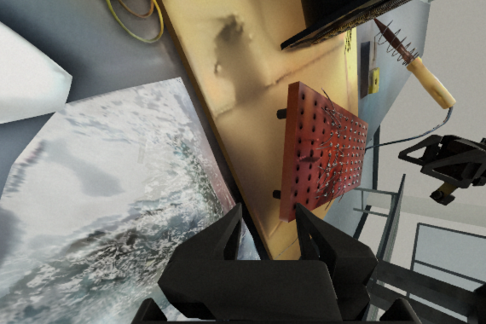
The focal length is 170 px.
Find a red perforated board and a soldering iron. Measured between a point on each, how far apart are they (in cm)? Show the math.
Red perforated board: pixel (328, 150), depth ≈ 25.4 cm
Soldering iron: pixel (432, 84), depth ≈ 41.2 cm
Difference in the image plane ≈ 36.2 cm
Depth difference = 41.2 - 25.4 = 15.8 cm
Total distance = √(difference in the image plane² + depth difference²) = √(36.2² + 15.8²) = 39.5 cm
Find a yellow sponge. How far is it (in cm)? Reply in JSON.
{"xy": [374, 78], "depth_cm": 46.5}
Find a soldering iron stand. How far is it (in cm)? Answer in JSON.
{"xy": [370, 54], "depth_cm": 43.8}
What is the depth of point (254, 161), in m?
0.202
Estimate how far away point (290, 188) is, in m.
0.192
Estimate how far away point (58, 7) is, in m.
0.091
